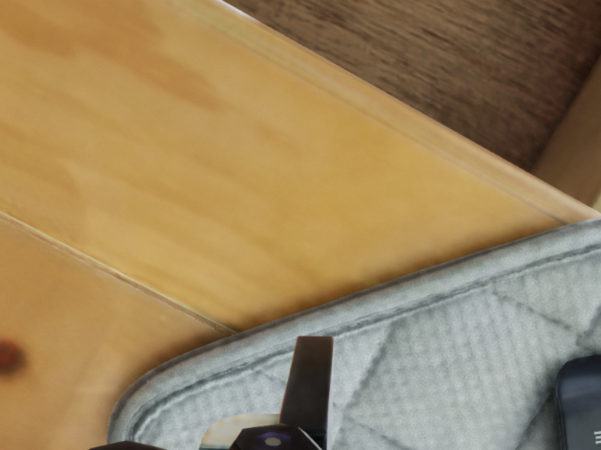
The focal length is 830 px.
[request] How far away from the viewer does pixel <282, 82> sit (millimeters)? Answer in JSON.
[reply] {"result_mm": 247}
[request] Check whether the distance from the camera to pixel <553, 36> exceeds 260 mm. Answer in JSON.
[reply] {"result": true}
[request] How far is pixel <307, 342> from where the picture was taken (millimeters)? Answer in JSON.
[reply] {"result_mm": 153}
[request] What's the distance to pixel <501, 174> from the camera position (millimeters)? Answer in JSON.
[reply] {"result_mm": 251}
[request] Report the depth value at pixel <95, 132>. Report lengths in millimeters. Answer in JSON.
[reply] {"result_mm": 252}
